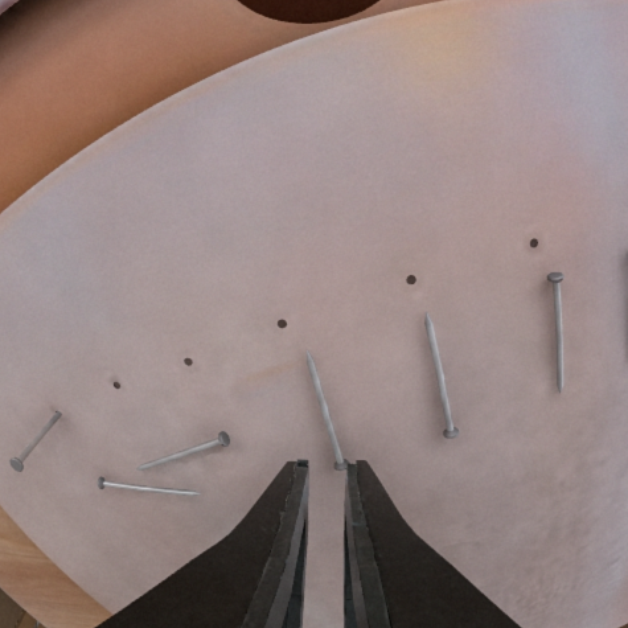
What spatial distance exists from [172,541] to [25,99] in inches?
6.41

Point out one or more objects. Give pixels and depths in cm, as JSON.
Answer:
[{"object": "silver nail", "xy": [310, 364], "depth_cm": 10.1}]

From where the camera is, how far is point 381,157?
8.6 cm

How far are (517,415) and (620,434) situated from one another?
0.163 feet

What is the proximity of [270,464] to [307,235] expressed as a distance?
6.9 cm

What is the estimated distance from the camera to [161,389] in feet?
0.355

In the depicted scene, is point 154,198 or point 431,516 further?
point 431,516

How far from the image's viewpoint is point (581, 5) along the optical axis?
6.7 centimetres

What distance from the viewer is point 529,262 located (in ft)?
0.302

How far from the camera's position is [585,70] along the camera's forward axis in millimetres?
73

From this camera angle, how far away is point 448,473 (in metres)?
0.116

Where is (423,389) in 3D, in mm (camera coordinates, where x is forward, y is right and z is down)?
(105, 30, 20)

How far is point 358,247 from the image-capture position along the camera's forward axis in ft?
0.305

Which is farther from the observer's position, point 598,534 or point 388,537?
point 598,534

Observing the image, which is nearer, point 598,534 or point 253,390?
point 253,390

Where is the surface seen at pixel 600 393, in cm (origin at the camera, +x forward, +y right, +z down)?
(10.4, 9.1, 2.5)

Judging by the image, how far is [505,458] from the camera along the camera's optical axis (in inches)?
4.47

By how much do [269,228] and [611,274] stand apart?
0.307 feet
